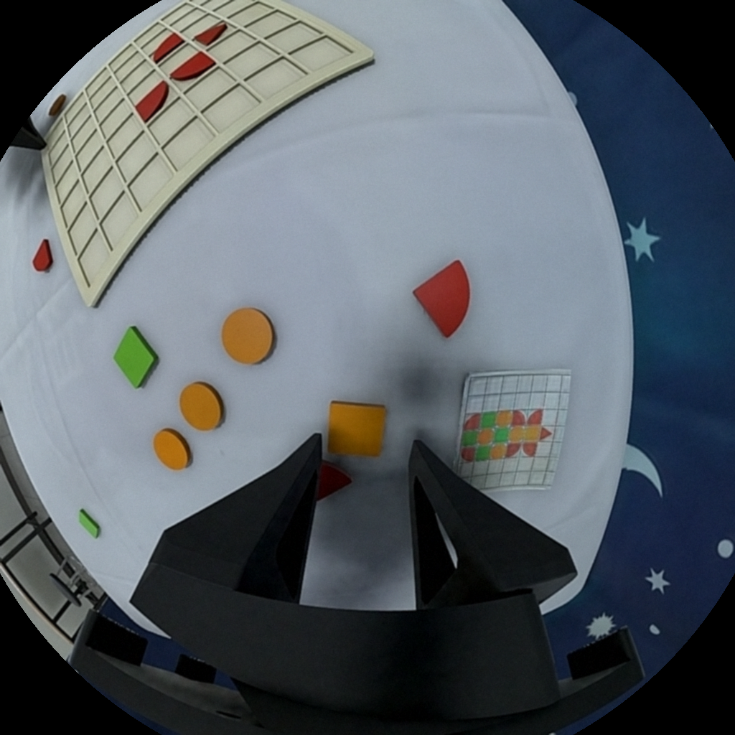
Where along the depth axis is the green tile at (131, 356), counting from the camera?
5 inches.
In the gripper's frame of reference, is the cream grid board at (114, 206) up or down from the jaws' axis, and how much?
Up by 5 inches.
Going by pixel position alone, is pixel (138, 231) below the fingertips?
No.
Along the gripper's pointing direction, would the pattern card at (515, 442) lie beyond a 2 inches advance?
No.
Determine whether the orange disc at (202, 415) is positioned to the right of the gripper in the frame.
No.
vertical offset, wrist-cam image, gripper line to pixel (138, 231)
Up by 4 inches.
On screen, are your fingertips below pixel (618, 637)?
No.
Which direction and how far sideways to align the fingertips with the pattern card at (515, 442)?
Right by 3 inches.
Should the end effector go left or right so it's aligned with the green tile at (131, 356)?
Left.
